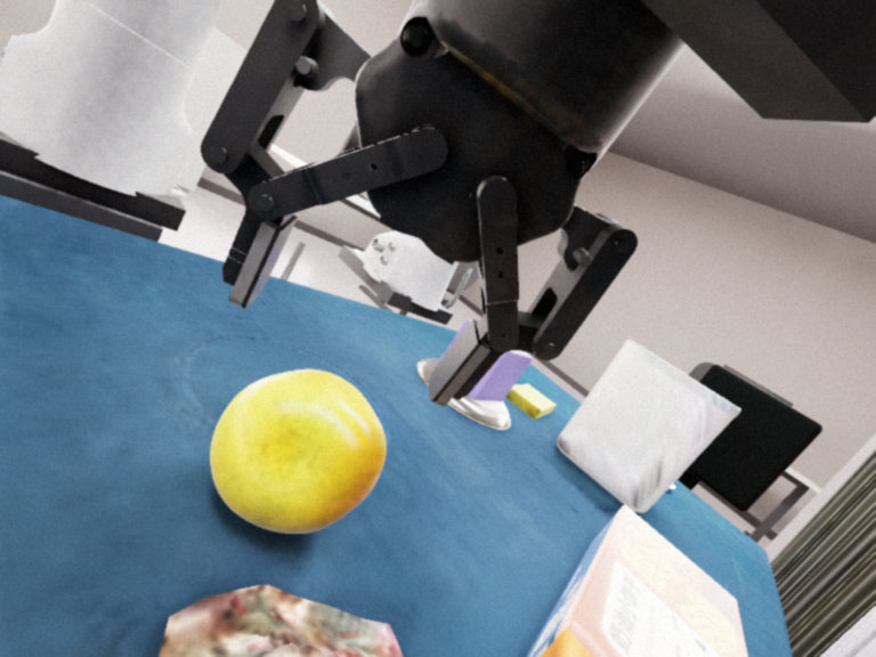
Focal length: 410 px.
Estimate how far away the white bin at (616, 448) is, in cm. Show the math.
Real size ~ 16.5 cm
Edge pixels: (604, 488), (684, 374)
Size in pixels = sqrt((684 - 604)**2 + (488 - 374)**2) = 139 px
Distance from the camera = focal length * real size / size in pixels = 410 * 16.5 / 139 = 48.7 cm
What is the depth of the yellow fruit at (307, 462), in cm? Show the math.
Real size ~ 6.9 cm
Edge pixels: (238, 393), (353, 508)
Size in pixels = sqrt((353 - 238)**2 + (508 - 393)**2) = 163 px
Distance from the camera = focal length * real size / size in pixels = 410 * 6.9 / 163 = 17.4 cm
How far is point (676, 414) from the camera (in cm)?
46.1
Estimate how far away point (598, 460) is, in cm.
49.9
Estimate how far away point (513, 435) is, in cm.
48.9
